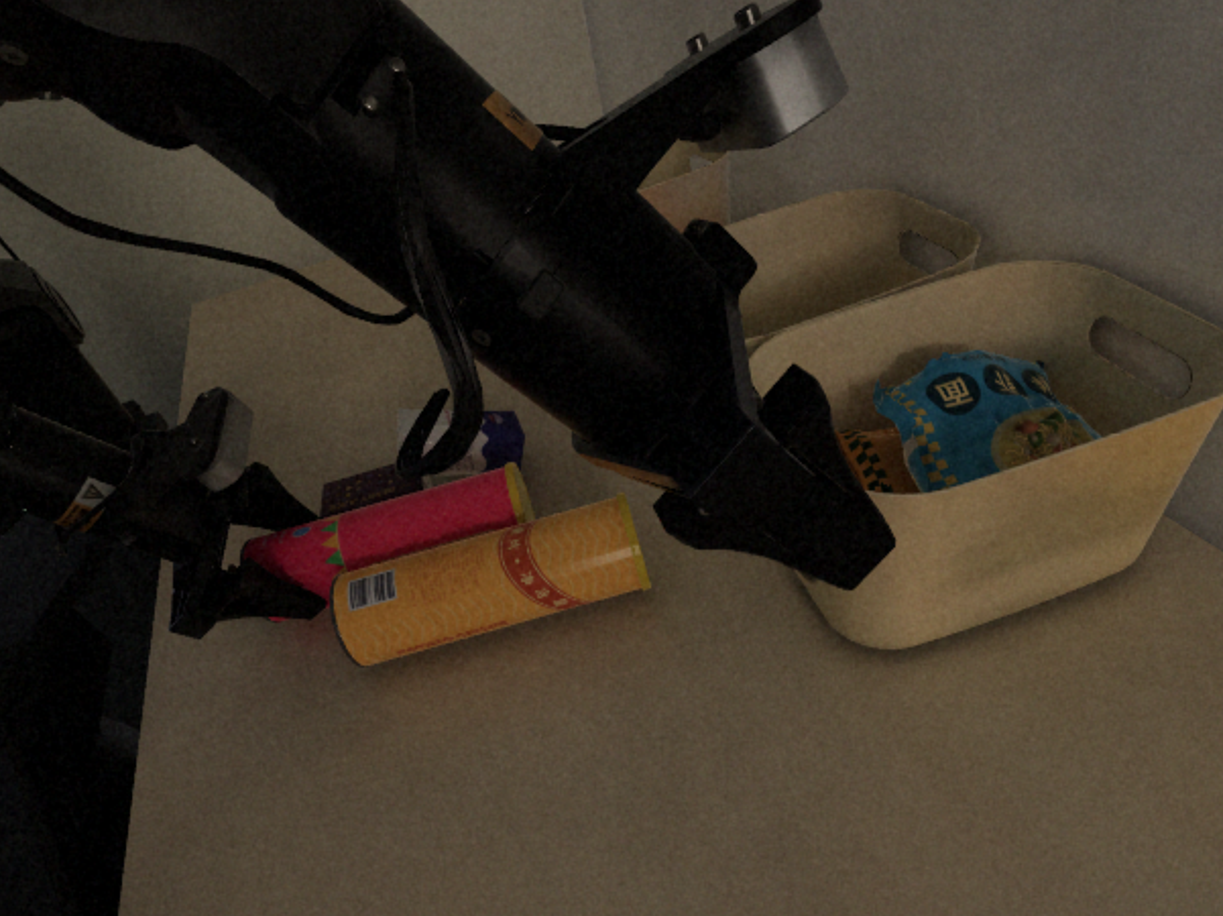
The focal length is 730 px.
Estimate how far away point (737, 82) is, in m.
0.17
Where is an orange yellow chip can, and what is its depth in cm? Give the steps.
Pixel: (580, 544)
Endpoints: (333, 626), (628, 543)
Apparent span = sqrt((628 - 333)**2 + (626 - 543)**2) = 306 px
Real span ~ 20.0 cm
Distance = focal length * real span / apparent span = 730 * 20.0 / 306 = 47.7 cm
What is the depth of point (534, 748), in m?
0.45
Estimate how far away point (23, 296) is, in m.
0.62
